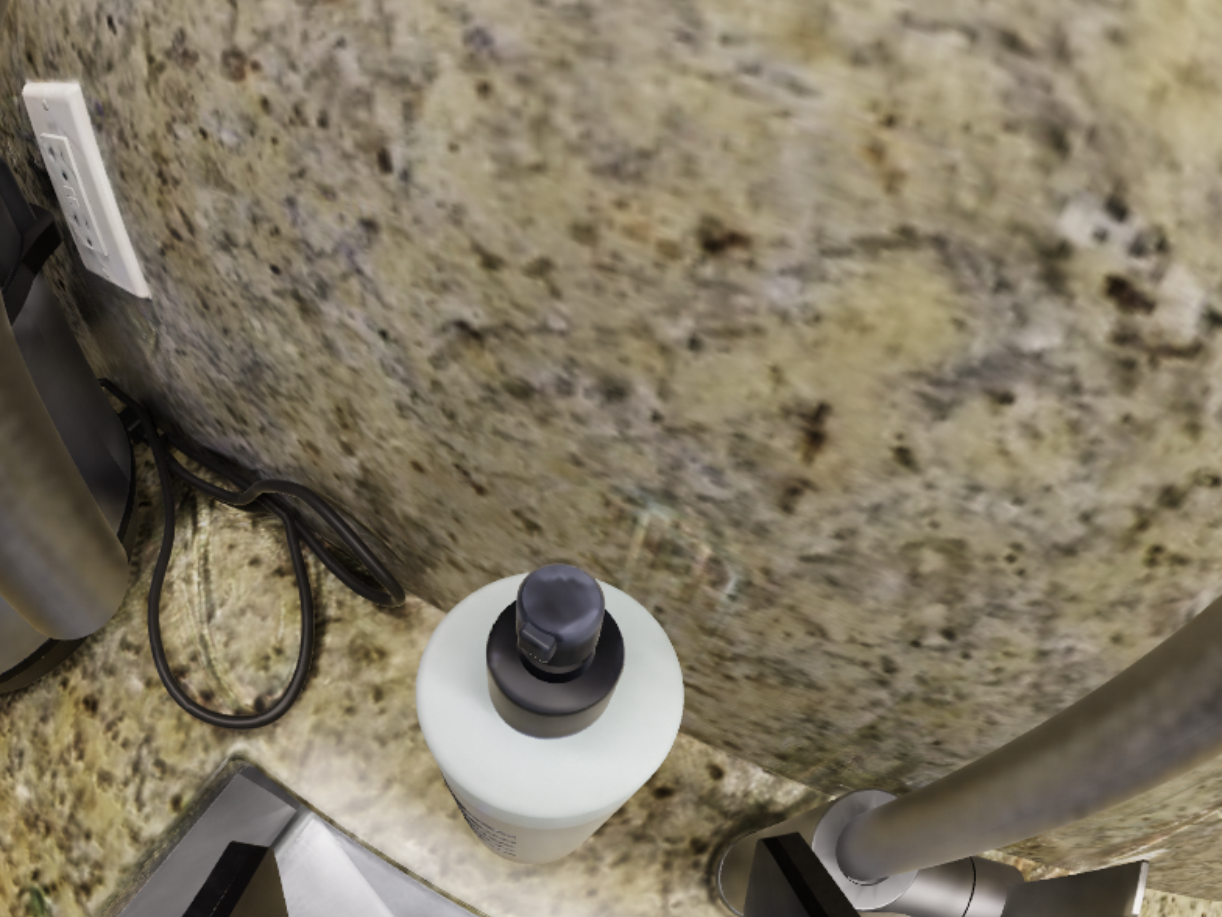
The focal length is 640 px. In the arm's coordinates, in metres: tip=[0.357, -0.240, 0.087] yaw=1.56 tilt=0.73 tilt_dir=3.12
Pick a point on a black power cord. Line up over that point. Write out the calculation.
Black power cord: pixel (134, 426)
Spot straight below the gripper: (517, 884)
Offset right in the image ~ -0.267 m
Offset up in the image ~ 0.255 m
Image right, in the arm's axes = (cos(yaw), sin(yaw)) = (cos(1.56), sin(1.56)) = (0.011, 1.000)
Image up, in the arm's axes = (-sin(yaw), cos(yaw)) = (-1.000, 0.011)
Move = offset right * image right + offset up * image up = -0.267 * (0.011, 1.000) + 0.255 * (-1.000, 0.011) = (-0.258, -0.264) m
Goal = tip + move = (0.357, -0.240) + (-0.258, -0.264) = (0.099, -0.504) m
Length of the move = sqrt((-0.258)**2 + (-0.264)**2) = 0.369 m
Lined up before moving (within 0.02 m)? 0.369 >= 0.02, so no
